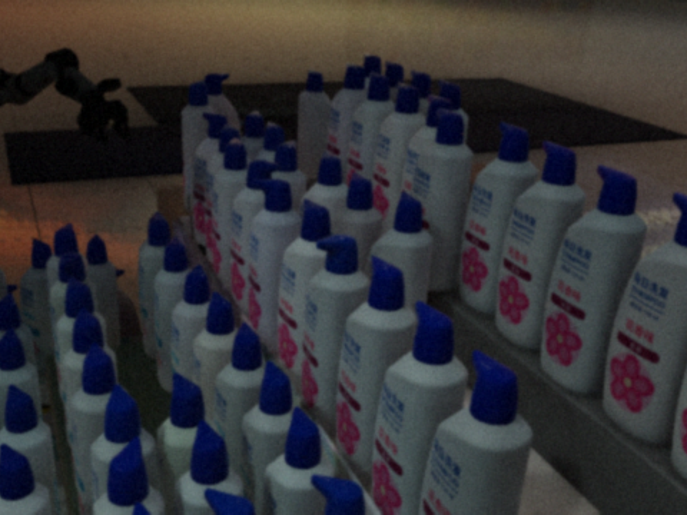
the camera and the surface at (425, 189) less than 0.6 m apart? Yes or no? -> no
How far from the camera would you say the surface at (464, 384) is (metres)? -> Approximately 0.688 m.
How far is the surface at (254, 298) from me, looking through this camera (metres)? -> About 1.089 m.
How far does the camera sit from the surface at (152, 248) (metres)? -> I'd estimate 1.266 m.
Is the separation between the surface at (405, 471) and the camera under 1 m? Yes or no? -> yes
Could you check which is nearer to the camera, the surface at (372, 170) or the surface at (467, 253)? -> The surface at (467, 253) is closest.
